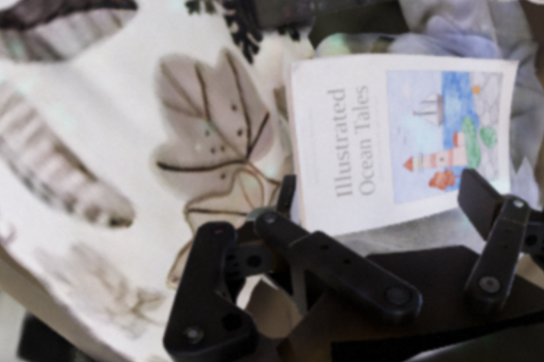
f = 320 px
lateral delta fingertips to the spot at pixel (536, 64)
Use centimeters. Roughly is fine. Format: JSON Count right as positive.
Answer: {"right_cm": 32}
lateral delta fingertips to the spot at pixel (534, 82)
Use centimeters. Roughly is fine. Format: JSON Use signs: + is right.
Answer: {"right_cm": 29}
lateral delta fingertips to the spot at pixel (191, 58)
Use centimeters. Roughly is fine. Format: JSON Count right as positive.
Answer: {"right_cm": -10}
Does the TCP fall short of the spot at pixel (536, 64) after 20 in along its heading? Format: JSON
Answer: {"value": false}
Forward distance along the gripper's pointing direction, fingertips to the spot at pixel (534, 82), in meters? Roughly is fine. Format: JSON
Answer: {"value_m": 0.24}
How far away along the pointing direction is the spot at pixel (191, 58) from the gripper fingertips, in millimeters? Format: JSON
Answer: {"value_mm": 17}
